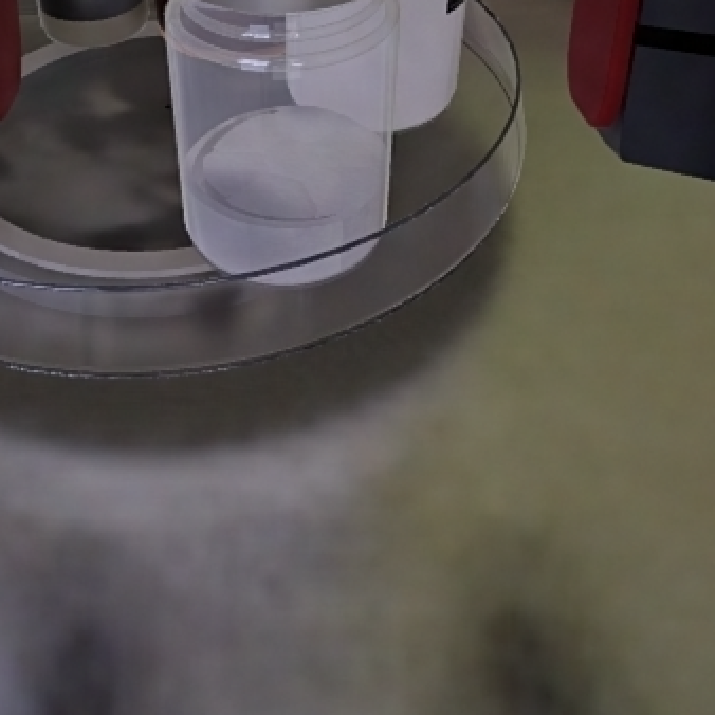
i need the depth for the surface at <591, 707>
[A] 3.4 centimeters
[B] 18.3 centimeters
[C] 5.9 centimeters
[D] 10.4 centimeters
B
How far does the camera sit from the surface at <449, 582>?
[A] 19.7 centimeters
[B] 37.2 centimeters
A
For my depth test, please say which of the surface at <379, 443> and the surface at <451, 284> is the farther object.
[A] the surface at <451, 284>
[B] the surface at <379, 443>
A
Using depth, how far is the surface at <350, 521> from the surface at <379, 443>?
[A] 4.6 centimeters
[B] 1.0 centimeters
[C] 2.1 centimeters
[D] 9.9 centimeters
C
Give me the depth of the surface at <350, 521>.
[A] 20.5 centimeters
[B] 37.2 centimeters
A
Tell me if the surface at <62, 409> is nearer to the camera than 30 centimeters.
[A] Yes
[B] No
A
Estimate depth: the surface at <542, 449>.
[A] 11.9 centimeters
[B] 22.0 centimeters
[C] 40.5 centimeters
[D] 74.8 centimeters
B
